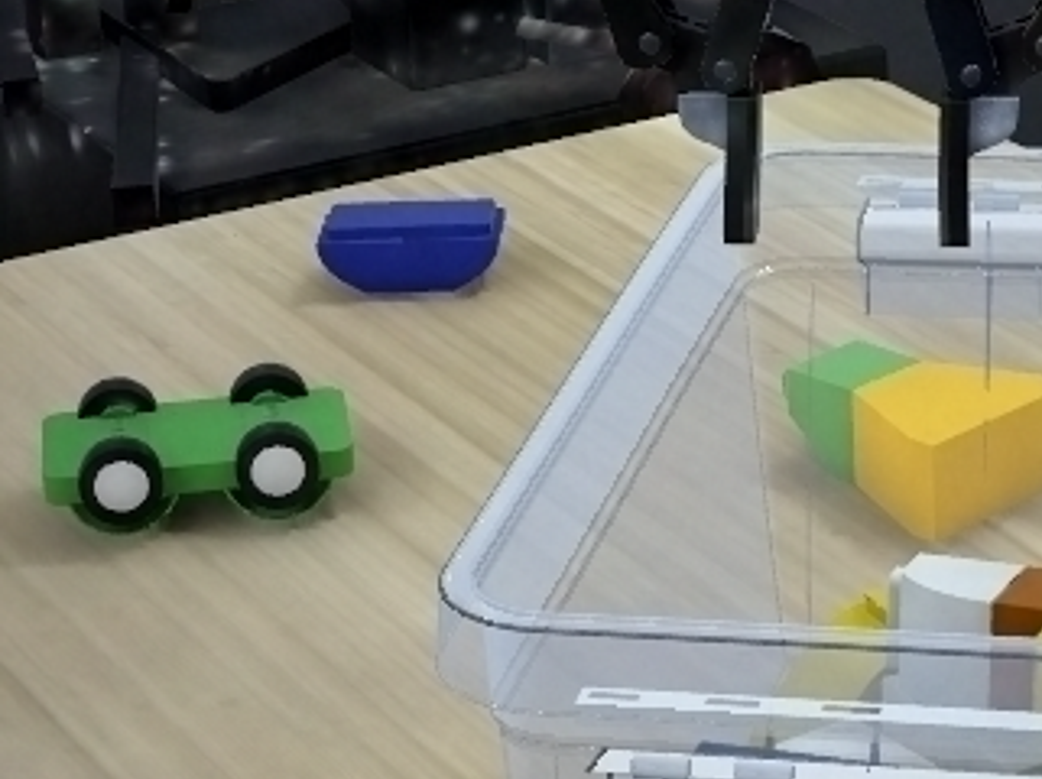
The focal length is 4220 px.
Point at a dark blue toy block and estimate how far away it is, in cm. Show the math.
Location: (475, 232)
Opposite edges: (315, 245), (499, 245)
Apparent size = 499 - 315 = 184 px
Physical size ≈ 6.4 cm
Distance = focal length × physical size / apparent size = 4220 × 6.4 / 184 = 146.8 cm
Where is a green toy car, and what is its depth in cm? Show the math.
Location: (267, 430)
Opposite edges: (42, 463), (350, 435)
Apparent size = √((350 - 42)² + (463 - 435)²) = 309 px
Physical size ≈ 9.4 cm
Distance = focal length × physical size / apparent size = 4220 × 9.4 / 309 = 128.4 cm
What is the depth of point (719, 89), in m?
1.018
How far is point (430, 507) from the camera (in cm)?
131.2
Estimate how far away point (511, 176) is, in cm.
160.0
